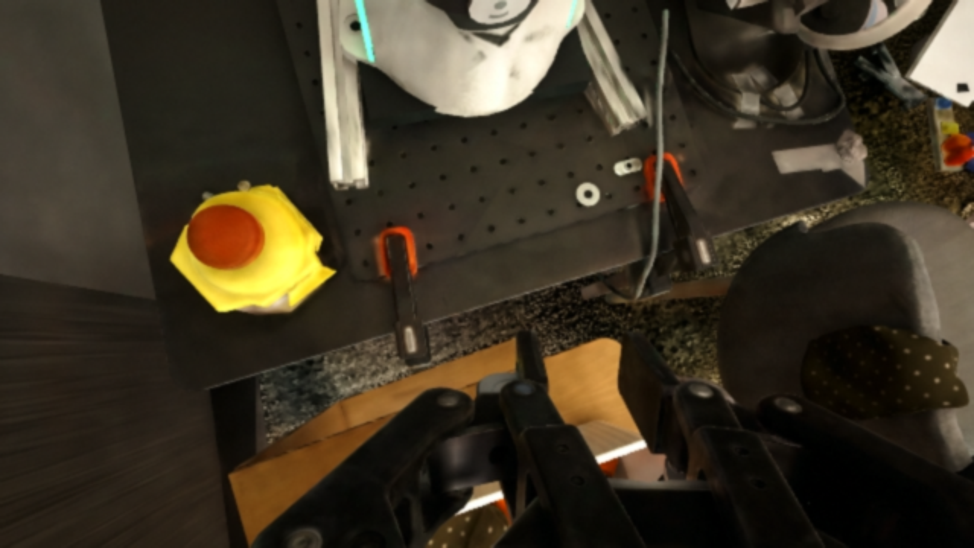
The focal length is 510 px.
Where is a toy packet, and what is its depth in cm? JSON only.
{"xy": [953, 143], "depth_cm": 139.0}
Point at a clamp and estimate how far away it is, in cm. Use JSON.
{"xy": [407, 312], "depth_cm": 35.8}
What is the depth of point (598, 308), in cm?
126.6
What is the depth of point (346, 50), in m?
0.367
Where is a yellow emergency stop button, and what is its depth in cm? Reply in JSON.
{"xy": [265, 248], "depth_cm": 32.8}
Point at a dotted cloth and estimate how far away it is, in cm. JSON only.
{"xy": [913, 372], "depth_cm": 45.0}
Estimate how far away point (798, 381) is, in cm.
64.0
